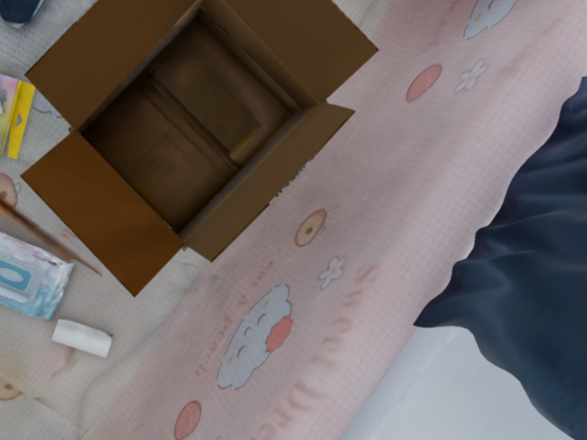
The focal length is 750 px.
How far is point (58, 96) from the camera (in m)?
1.031
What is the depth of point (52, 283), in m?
1.266
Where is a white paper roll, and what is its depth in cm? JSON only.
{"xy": [62, 331], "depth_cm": 128.3}
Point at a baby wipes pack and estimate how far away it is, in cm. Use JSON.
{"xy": [41, 272], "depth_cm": 126.5}
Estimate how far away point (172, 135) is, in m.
1.269
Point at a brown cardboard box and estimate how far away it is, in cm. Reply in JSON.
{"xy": [165, 127], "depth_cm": 126.6}
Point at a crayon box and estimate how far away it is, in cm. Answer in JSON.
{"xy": [15, 90], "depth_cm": 124.0}
